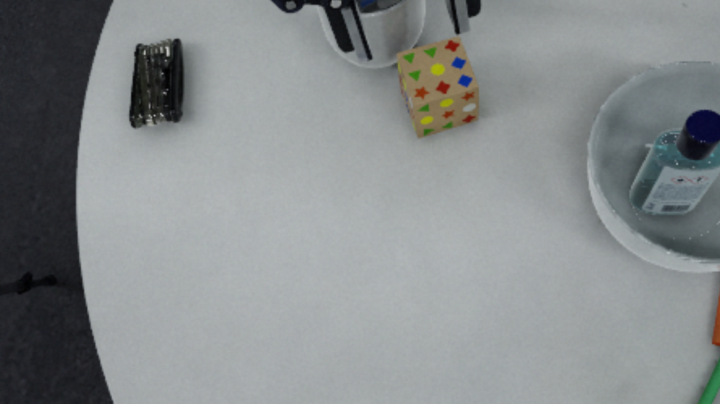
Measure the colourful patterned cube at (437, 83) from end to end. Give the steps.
Real size ≈ 7.3 cm
Edges: (425, 45), (452, 127)
Size in pixels = √((452 - 425)² + (127 - 45)²) = 86 px
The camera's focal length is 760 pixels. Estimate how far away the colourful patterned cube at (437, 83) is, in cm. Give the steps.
Depth = focal length × real size / size in pixels = 760 × 7.3 / 86 = 64.5 cm
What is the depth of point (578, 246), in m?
0.590
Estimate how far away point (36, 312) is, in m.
1.445
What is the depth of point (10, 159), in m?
1.597
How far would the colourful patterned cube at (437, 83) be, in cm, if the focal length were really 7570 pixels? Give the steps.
Depth = focal length × real size / size in pixels = 7570 × 7.3 / 86 = 642.6 cm
